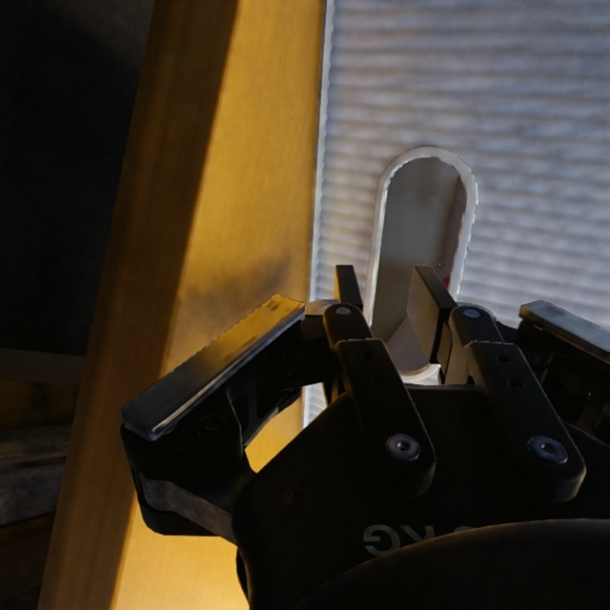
[request] Compute the depth of the spot at pixel (551, 172) in camera coordinates.
[reply] 150 mm
[request] Compute the depth of the spot at pixel (400, 315) in camera coordinates.
[reply] 428 mm
[request] Compute the depth of the spot at pixel (183, 340) in camera coordinates.
[reply] 139 mm
[request] Compute the depth of the spot at pixel (507, 473) in camera coordinates.
[reply] 76 mm
[request] Compute the depth of the spot at pixel (192, 290) in camera coordinates.
[reply] 137 mm
